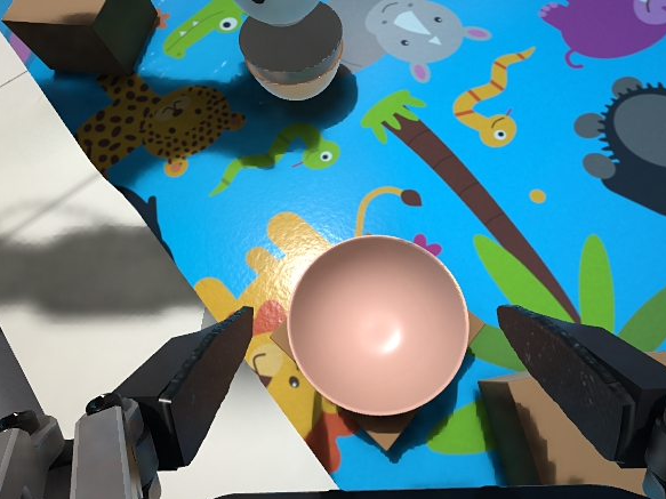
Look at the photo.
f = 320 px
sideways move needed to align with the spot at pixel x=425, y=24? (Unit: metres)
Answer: right by 0.059 m
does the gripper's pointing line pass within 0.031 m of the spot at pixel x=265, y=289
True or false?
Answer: false
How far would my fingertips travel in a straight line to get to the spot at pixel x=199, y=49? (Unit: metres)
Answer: 0.318 m
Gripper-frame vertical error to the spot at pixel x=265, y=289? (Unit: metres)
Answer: down by 0.027 m
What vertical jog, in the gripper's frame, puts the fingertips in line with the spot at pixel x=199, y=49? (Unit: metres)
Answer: up by 0.165 m
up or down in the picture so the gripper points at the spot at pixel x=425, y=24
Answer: up
